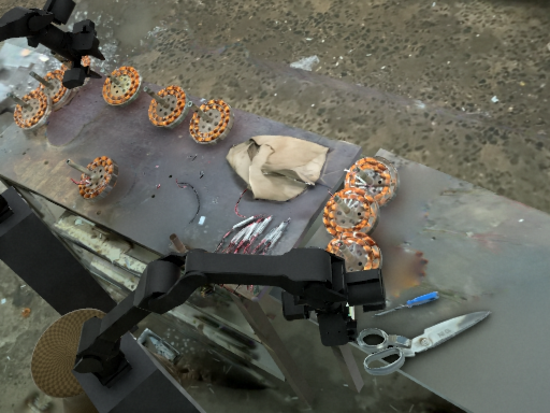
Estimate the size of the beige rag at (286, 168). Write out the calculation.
True span ≈ 21.8 cm
Edge pixels: (230, 165), (319, 171)
Span in pixels = √((319 - 230)² + (171 - 165)²) = 89 px
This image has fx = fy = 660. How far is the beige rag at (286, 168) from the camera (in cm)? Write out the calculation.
Distance = focal length · true span / span in pixels = 660 · 21.8 / 89 = 161.7 cm
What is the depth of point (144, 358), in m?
1.354
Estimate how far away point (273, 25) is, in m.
3.422
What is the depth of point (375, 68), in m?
3.038
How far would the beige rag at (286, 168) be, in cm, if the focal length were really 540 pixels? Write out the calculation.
Distance = focal length · true span / span in pixels = 540 · 21.8 / 89 = 132.3 cm
